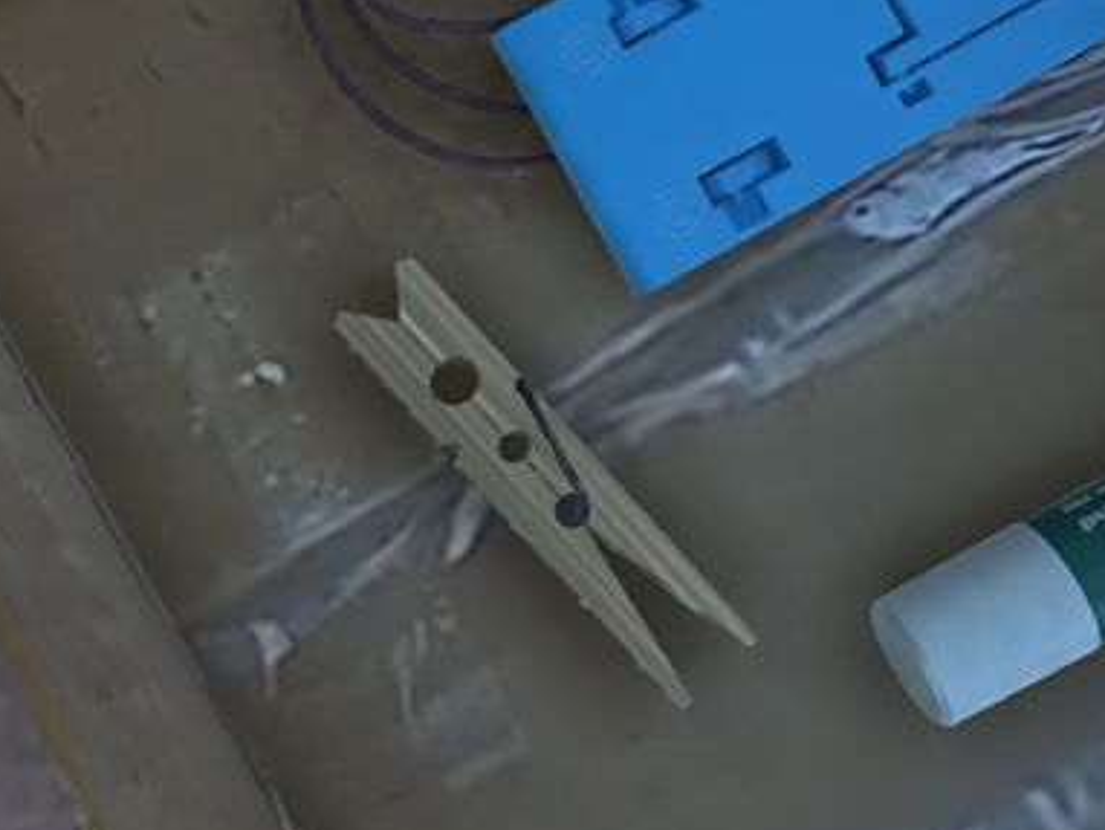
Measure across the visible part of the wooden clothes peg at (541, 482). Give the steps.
Actual size ≈ 1.3 cm
Edge pixels: (503, 517), (583, 445)
Size in pixels = √((583 - 503)² + (517 - 445)²) = 108 px
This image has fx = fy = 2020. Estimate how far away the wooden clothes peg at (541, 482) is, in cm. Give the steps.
Distance from the camera = focal length · actual size / size in pixels = 2020 · 1.3 / 108 = 24.3 cm
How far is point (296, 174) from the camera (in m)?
0.254
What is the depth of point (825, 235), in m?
0.250
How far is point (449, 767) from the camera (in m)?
0.242
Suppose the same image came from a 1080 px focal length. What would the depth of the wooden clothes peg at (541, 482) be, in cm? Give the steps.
Distance from the camera = focal length · actual size / size in pixels = 1080 · 1.3 / 108 = 13.0 cm
